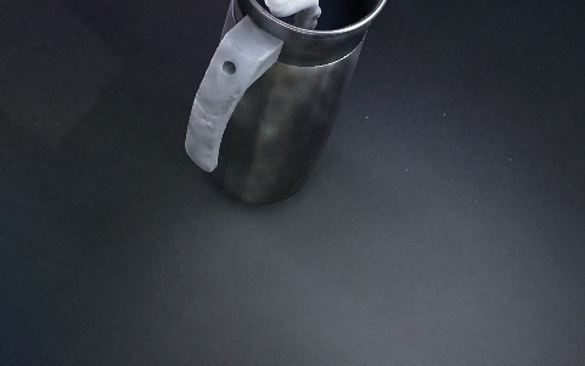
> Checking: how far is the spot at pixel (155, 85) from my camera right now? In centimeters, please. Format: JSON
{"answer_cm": 58.0}
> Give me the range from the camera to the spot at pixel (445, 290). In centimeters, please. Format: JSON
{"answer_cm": 55.5}
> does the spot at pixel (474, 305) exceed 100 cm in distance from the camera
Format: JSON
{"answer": false}
